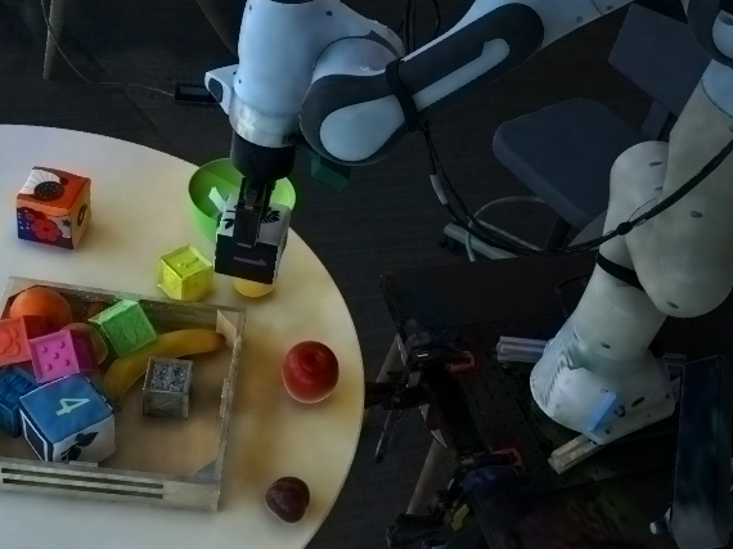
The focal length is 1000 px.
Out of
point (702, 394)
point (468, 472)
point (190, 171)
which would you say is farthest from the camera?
point (190, 171)

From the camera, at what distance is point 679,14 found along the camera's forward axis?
1526mm

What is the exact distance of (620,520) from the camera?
52.55 inches

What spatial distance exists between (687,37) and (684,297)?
1.620 meters

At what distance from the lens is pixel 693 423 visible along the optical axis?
0.735 m

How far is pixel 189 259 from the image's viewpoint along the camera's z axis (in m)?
1.409

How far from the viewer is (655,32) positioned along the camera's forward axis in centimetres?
259.7

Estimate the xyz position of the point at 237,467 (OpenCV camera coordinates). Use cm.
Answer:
(-15.9, 23.8, 124.7)

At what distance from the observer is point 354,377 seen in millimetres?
1381

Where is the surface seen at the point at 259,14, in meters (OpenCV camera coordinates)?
(-0.106, -0.260, 1.035)

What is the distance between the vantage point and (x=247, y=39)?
3.473 feet

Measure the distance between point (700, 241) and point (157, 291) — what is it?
744 mm

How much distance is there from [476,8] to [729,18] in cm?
23.5

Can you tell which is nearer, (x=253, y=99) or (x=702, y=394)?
(x=702, y=394)

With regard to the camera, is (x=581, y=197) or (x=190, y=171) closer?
(x=190, y=171)

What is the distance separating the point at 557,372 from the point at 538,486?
159 millimetres

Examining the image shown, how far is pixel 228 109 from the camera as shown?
114.3 cm
